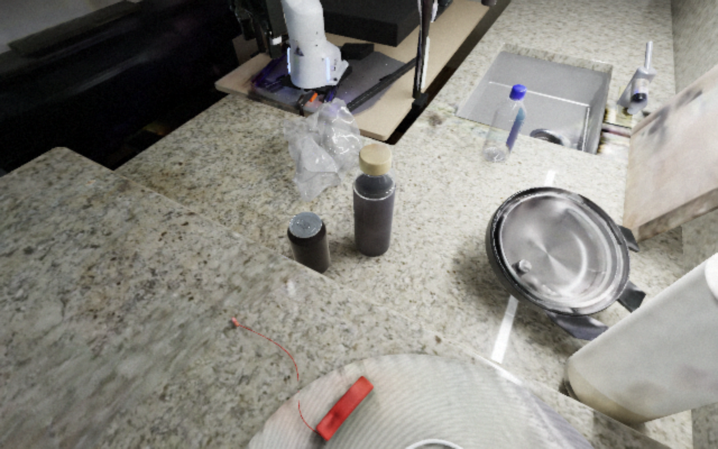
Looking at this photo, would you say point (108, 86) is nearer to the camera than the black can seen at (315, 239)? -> no
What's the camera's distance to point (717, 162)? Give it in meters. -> 0.581 meters
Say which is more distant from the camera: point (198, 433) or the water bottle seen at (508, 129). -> the water bottle seen at (508, 129)
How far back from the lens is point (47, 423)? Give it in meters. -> 0.382 meters
